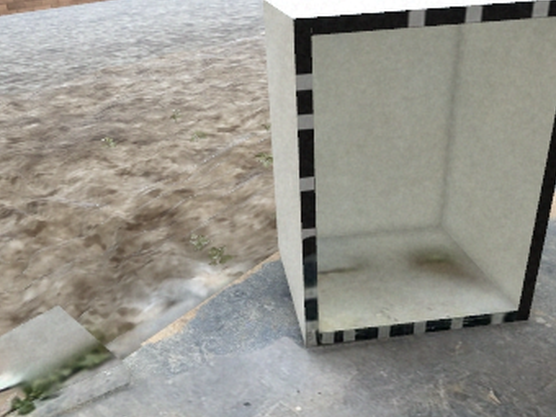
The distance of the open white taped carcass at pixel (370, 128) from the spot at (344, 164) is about 7.7 centimetres.
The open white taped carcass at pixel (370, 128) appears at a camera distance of 88.0 centimetres.
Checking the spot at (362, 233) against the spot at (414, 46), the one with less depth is the spot at (414, 46).
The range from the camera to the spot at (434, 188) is 94.9 centimetres.
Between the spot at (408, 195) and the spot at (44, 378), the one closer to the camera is the spot at (44, 378).
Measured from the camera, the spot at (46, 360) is 70.7 centimetres away.
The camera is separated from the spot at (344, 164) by 90.5 centimetres.
